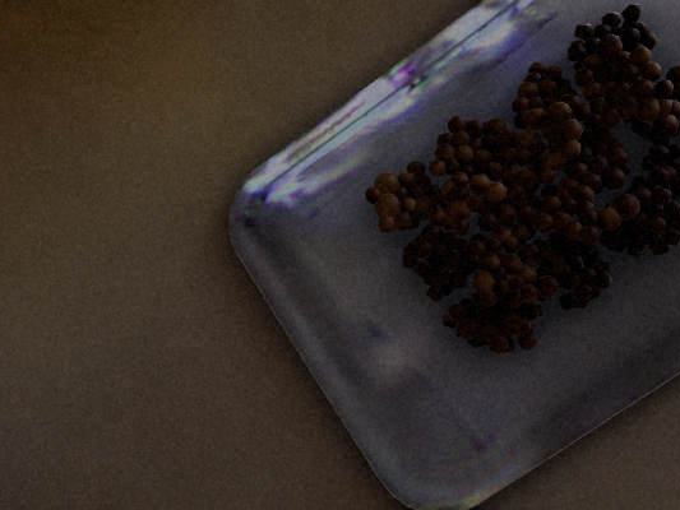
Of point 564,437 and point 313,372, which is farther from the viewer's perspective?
point 313,372

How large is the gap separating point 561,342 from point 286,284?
3.95 inches

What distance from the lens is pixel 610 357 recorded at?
21.1cm

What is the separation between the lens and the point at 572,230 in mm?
203

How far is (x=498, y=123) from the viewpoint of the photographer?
22.1 centimetres

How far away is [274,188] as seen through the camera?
244mm

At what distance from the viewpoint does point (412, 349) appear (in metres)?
0.225

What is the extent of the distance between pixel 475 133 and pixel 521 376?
0.086m

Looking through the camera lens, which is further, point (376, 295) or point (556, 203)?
point (376, 295)

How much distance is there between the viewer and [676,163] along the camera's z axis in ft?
0.706

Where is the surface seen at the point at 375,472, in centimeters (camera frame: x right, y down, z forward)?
(1.2, 7.6, 21.9)

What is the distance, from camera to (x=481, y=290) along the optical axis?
0.208 metres

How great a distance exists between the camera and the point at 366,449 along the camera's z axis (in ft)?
0.720

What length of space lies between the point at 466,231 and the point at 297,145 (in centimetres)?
7.2

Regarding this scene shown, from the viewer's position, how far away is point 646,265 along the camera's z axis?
0.213 m

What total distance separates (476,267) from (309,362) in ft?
0.226

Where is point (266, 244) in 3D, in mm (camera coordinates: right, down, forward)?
(-28, -4, 242)

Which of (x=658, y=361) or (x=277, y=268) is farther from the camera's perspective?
(x=277, y=268)

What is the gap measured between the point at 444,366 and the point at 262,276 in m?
0.075

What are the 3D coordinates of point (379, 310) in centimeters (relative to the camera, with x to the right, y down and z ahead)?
(1.4, 2.0, 22.9)

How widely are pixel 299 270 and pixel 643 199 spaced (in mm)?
120
